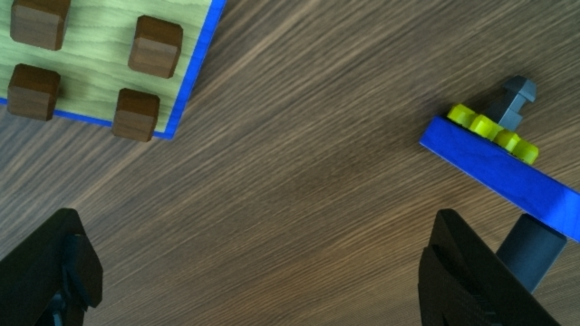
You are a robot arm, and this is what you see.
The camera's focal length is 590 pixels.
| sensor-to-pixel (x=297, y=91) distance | 22 cm |
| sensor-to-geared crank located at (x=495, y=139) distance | 21 cm |
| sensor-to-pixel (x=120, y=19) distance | 17 cm |
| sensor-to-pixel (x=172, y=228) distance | 30 cm |
